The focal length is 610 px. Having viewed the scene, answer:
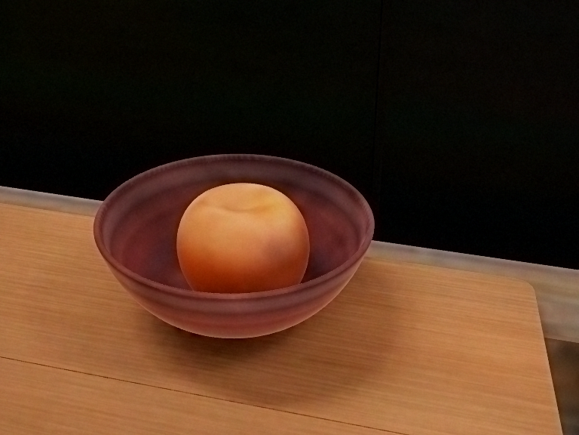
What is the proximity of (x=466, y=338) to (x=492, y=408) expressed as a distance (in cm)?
5.1

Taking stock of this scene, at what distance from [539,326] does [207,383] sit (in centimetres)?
19.7

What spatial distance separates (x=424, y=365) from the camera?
33.1cm

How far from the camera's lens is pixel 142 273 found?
357 millimetres

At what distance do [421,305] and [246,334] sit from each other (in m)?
0.123

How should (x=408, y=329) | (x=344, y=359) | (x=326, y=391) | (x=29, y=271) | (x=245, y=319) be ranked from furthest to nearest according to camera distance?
(x=29, y=271) → (x=408, y=329) → (x=344, y=359) → (x=326, y=391) → (x=245, y=319)

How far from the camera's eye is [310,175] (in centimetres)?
39.7

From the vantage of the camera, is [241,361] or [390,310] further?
[390,310]

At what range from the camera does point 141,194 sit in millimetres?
379

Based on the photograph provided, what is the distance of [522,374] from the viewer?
12.88 inches

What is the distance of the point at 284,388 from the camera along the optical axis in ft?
1.028

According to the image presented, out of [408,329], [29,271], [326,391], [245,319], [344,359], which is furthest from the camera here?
[29,271]

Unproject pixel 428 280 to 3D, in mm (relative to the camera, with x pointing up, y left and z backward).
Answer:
(-41, -91, -397)

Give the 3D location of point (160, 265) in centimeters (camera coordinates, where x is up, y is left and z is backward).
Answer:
(-2.9, 7.9, -37.4)

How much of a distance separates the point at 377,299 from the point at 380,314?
0.014m

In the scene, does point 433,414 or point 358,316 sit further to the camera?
point 358,316

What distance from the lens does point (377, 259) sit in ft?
1.367

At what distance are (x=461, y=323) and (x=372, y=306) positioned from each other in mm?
53

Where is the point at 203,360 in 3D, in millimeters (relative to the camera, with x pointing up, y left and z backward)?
(-77, 46, -329)

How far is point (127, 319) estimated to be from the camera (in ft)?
1.169

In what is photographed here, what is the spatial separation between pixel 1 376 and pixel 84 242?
0.128 m

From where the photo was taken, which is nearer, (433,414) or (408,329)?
(433,414)

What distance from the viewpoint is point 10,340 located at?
1.110ft
